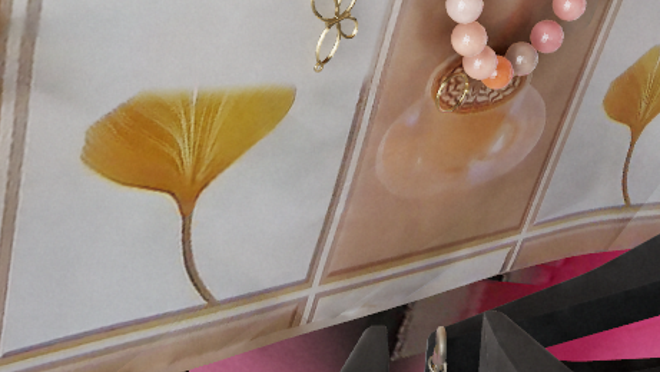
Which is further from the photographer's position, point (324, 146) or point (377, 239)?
point (377, 239)

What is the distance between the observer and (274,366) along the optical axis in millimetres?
601

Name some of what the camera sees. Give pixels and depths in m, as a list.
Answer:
- pink bead bracelet (518,60): 0.279 m
- gold open butterfly charm (355,29): 0.238 m

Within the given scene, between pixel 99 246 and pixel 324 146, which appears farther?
pixel 324 146

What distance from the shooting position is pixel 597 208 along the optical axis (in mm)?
378

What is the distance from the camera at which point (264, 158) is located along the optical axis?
0.242m

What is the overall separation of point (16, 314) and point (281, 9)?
90 mm

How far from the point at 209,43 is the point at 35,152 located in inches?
1.72

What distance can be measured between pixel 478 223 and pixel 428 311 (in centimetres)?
21.2

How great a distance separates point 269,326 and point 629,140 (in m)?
0.167

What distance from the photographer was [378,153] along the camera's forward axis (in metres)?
0.271

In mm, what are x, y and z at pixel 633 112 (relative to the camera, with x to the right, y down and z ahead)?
(113, -27, 357)

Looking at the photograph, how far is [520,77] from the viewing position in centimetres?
29.9

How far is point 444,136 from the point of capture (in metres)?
0.289

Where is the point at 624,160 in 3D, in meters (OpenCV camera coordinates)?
(0.114, -0.010, 0.372)

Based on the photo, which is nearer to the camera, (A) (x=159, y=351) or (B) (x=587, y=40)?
(A) (x=159, y=351)

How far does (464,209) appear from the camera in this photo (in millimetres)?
317

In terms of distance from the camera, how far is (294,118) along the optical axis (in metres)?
0.242
